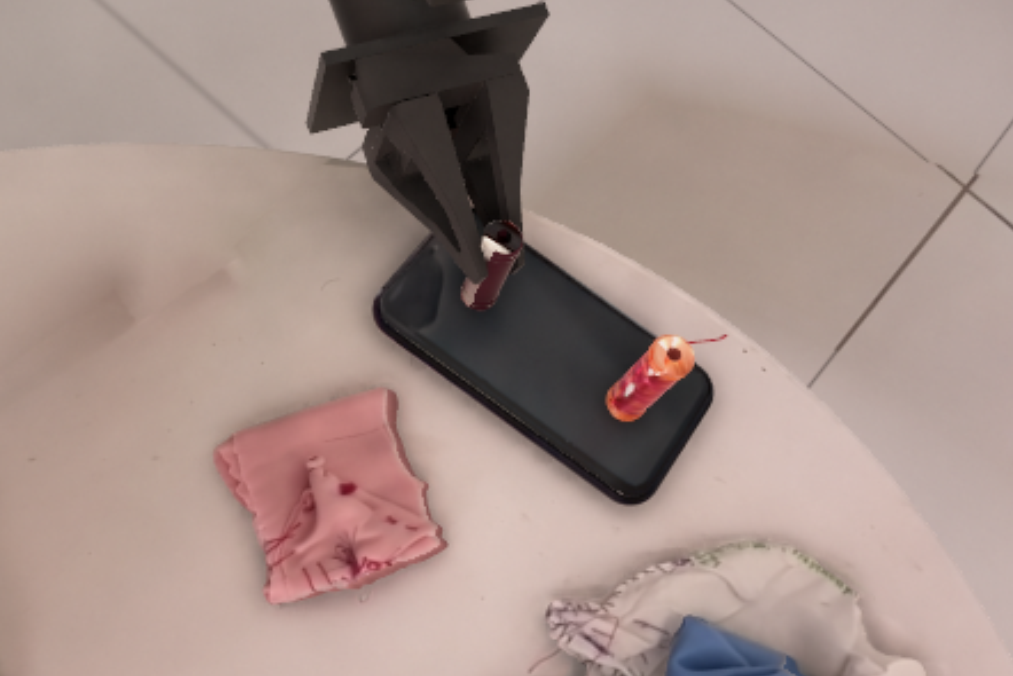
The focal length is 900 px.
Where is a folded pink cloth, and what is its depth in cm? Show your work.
Location: (319, 537)
Edge pixels: (298, 410), (361, 588)
Size in pixels = √((361 − 298)² + (588 − 410)²) = 189 px
True size ≈ 8.3 cm
Depth = focal length × true size / size in pixels = 900 × 8.3 / 189 = 39.5 cm
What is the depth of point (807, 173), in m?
1.33
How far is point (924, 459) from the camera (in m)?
1.19
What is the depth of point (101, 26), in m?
1.22
